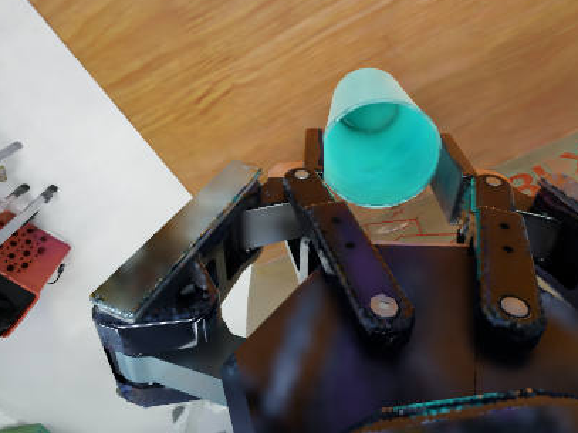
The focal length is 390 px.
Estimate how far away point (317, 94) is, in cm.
27.9
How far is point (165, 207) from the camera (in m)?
1.246
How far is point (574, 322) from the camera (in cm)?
8.0
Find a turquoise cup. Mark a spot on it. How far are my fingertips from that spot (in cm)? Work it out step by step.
Where the fingertips would meet: at (375, 148), depth: about 17.0 cm
Turquoise cup: at (382, 131), depth: about 21.8 cm
Forward = object depth - fingertip depth = 21.8 - 17.0 = 4.8 cm
Right of the fingertips: about 1.0 cm
Down from the fingertips: about -1.3 cm
Straight-line distance = sqrt(forward^2 + right^2 + down^2) = sqrt(4.8^2 + 1.0^2 + (-1.3)^2) = 5.1 cm
